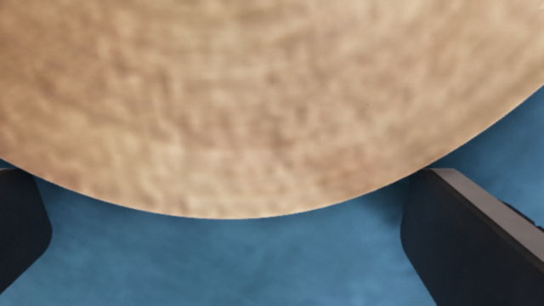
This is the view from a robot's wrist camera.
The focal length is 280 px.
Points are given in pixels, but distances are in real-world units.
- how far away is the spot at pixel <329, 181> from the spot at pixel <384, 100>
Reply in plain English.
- The 3D distance between the spot at pixel <384, 100> and the spot at pixel <329, 181> comes to 0.7 in.
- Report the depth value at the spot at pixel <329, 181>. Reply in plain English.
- The picture puts the spot at pixel <329, 181> at a depth of 2.3 in.
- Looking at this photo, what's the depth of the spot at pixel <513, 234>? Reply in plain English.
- The distance from the camera to the spot at pixel <513, 234> comes out to 1.5 in.
